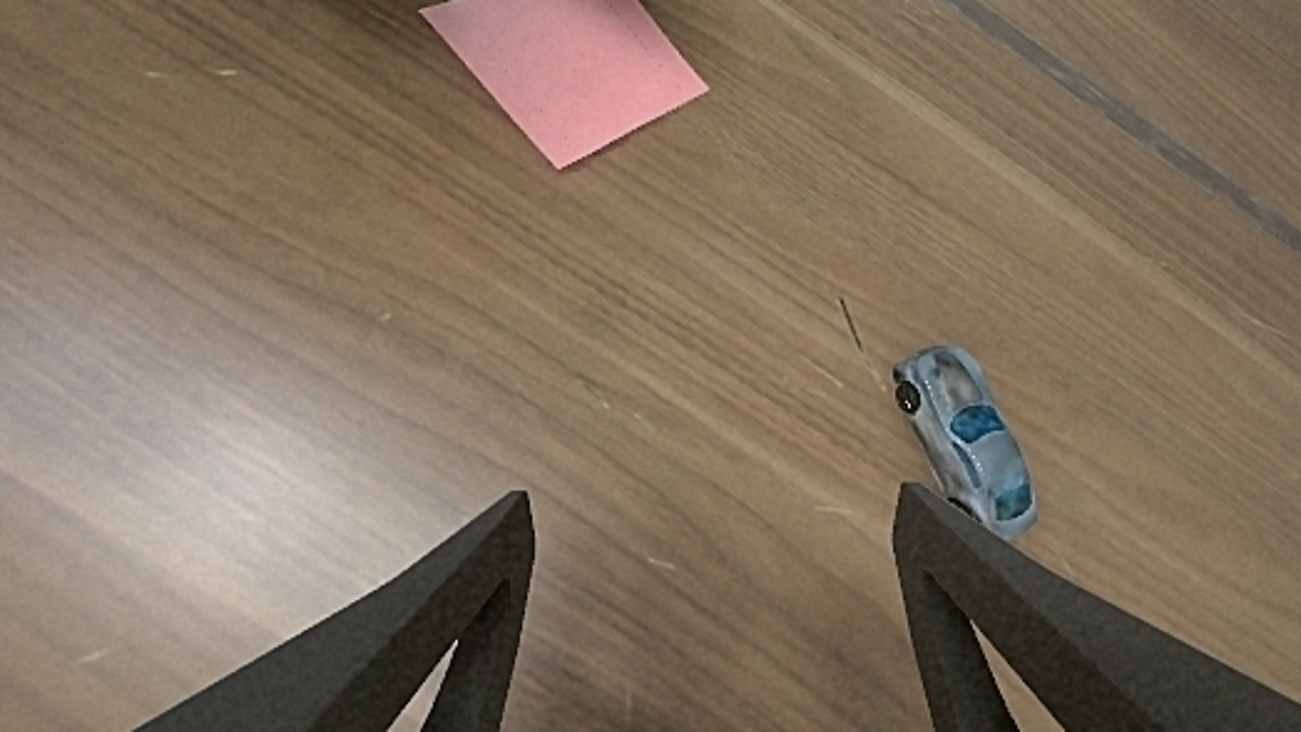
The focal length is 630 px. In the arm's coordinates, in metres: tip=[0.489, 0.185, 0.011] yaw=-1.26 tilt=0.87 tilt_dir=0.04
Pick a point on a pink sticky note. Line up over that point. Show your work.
Pink sticky note: at (560, 61)
Going straight down, the gripper lands at: (627, 533)
Offset right in the image ≈ -0.031 m
Offset up in the image ≈ 0.164 m
Image right, in the arm's axes = (cos(yaw), sin(yaw)) = (cos(-1.26), sin(-1.26)) = (0.306, -0.952)
Image up, in the arm's axes = (-sin(yaw), cos(yaw)) = (0.952, 0.306)
Move = offset right × image right + offset up × image up = -0.031 × (0.306, -0.952) + 0.164 × (0.952, 0.306) = (0.147, 0.080) m
Goal = tip + move = (0.489, 0.185) + (0.147, 0.080) = (0.636, 0.265) m
Length of the move = √(0.147² + 0.080²) = 0.167 m
Lined up before the move (within 0.02 m)? 0.167 ≥ 0.02, so no
